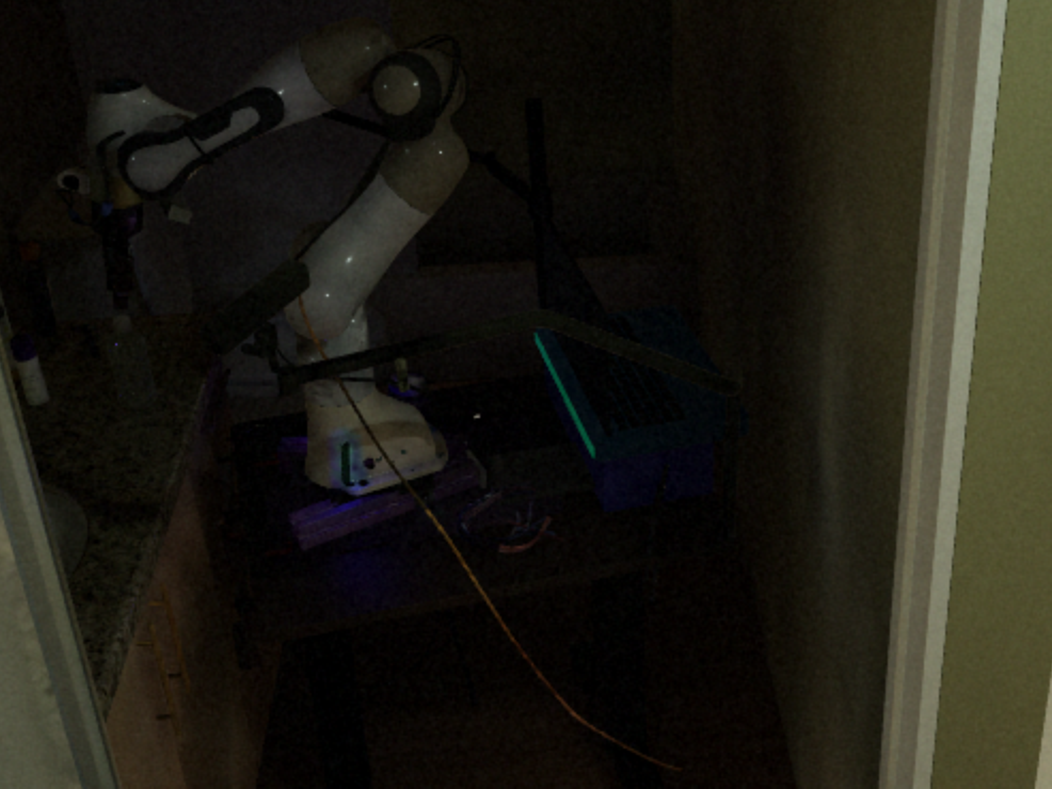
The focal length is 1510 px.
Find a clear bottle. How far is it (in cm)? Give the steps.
Position in the image: (141, 393)
Edge pixels: (123, 332), (139, 409)
Apparent size = √((139 - 123)² + (409 - 332)²) = 79 px
Physical size ≈ 13.4 cm
Distance from the camera = focal length × physical size / apparent size = 1510 × 13.4 / 79 = 256.1 cm
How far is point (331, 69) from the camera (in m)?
2.140
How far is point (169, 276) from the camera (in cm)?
366.0
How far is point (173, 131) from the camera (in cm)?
214.2
